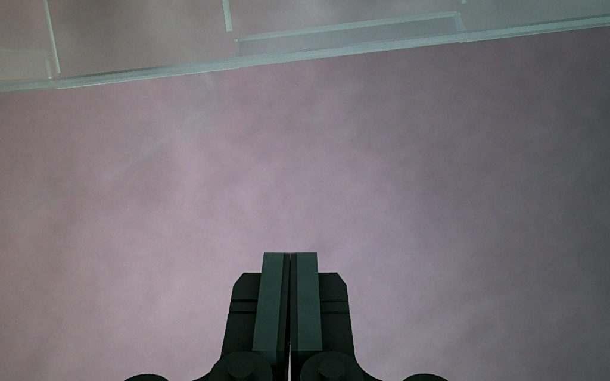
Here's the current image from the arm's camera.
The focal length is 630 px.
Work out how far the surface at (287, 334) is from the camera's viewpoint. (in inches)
5.7 in.
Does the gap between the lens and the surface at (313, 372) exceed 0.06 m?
Yes.
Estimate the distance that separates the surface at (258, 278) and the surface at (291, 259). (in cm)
0.9 cm.
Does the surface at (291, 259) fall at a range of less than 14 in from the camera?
Yes.
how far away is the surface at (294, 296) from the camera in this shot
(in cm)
14.4 cm.
